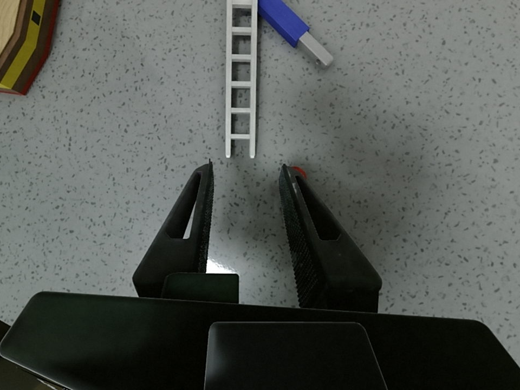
Of the blue bar and the ladder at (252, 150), the one with less distance to the fingertips is the ladder.
The camera is separated from the point at (30, 1) by 17 centimeters.
The side of the gripper that the point at (46, 2) is on is the left.
